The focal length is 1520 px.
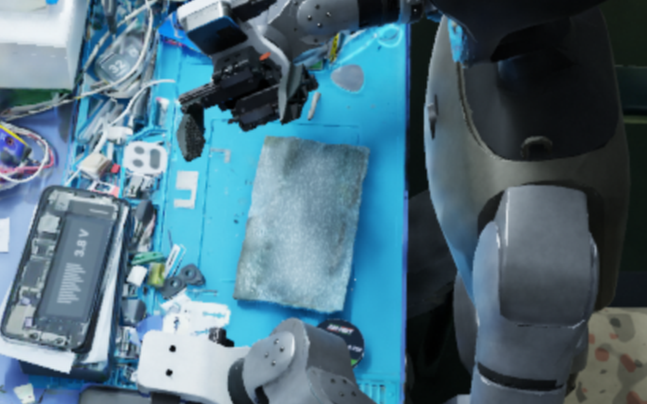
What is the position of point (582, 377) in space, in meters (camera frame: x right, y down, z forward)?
(0.278, 0.188, 1.644)

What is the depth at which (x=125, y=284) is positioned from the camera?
135.0 centimetres

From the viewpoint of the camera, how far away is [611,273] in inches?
46.25

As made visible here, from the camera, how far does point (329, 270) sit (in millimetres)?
1360

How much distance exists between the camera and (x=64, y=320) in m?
1.282

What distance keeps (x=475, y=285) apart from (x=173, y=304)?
0.368 meters

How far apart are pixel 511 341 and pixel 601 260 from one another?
14.0 centimetres

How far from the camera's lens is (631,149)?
2.366m

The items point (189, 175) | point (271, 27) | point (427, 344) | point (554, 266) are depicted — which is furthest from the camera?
point (427, 344)

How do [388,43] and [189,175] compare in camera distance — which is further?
[388,43]

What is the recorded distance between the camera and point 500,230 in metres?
1.045

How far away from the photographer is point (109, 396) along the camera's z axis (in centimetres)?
128.7

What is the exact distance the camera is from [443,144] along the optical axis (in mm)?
1118

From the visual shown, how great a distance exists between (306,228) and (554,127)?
1.232 feet

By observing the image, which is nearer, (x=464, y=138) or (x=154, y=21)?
(x=464, y=138)

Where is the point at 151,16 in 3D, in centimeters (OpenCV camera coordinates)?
(-16.7, -17.9, 146.6)

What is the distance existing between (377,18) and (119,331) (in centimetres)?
36.0
